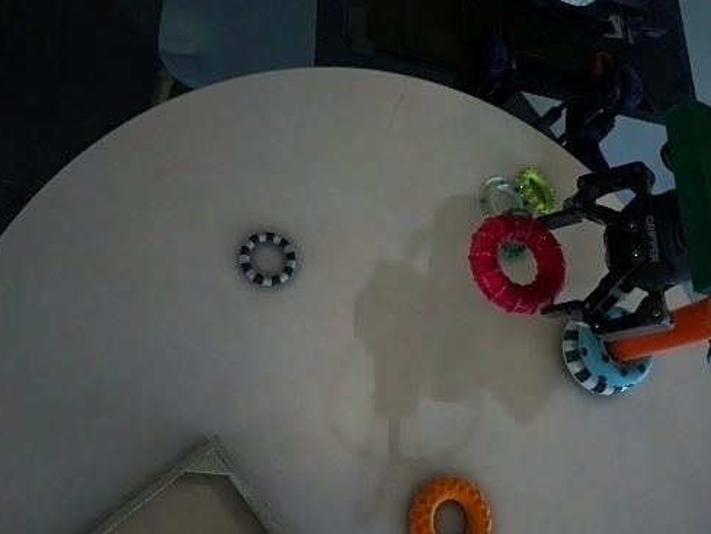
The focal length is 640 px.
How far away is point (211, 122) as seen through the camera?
0.73 metres

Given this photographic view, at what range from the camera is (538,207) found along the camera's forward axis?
80.2cm

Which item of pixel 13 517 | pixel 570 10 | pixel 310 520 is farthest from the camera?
pixel 570 10

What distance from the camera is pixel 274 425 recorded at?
0.65 m

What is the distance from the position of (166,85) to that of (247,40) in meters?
0.22

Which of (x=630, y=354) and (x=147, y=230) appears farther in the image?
(x=630, y=354)

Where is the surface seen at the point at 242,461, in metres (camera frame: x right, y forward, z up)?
(-0.111, 0.629, -0.191)

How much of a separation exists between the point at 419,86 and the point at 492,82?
17.8 cm

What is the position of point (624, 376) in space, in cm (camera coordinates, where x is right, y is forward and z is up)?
(31.1, 72.8, -12.6)

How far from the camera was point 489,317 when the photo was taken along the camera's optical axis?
76.2cm

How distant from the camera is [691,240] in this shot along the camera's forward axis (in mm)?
403

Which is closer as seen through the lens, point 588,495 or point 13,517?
point 13,517

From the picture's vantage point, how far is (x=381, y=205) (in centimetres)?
76.6

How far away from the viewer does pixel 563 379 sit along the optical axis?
2.514ft

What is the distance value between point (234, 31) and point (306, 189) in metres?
0.92

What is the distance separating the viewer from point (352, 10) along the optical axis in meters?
0.91

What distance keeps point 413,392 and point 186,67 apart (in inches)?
40.81
